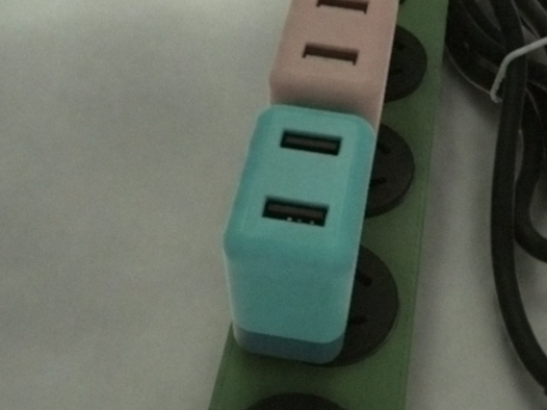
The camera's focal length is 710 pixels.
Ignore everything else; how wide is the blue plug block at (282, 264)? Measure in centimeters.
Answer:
2.6
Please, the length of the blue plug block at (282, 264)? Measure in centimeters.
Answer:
5.6
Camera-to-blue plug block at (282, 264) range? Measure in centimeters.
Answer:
13.4
